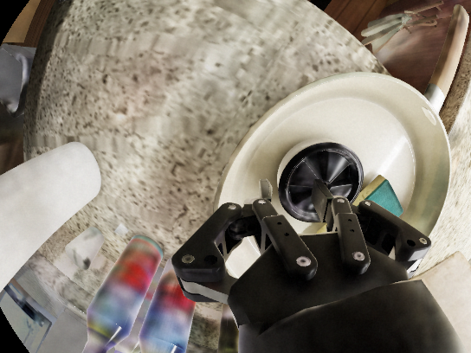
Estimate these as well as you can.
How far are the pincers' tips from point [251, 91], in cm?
~9.8 cm
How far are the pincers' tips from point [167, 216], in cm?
~16.0 cm
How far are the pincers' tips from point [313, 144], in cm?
~4.3 cm
